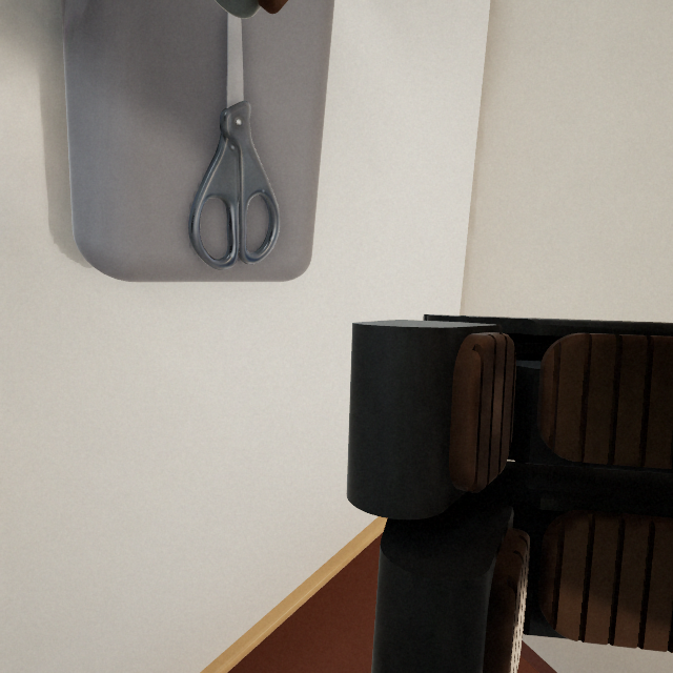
Does the surface at column 448, row 436 lie farther from the camera than the scissors at column 232, row 171? (yes/no)
no
In three-dimensional space, how far apart are the scissors at column 232, row 171 and the surface at column 448, row 436? Use a full sentence.
The Euclidean distance from the scissors at column 232, row 171 to the surface at column 448, row 436 measures 24.9 cm.
Please estimate how far the surface at column 605, row 441 lies from the surface at column 150, row 145. Use a full sentence.
The Euclidean distance from the surface at column 605, row 441 to the surface at column 150, row 145 measures 24.3 cm.
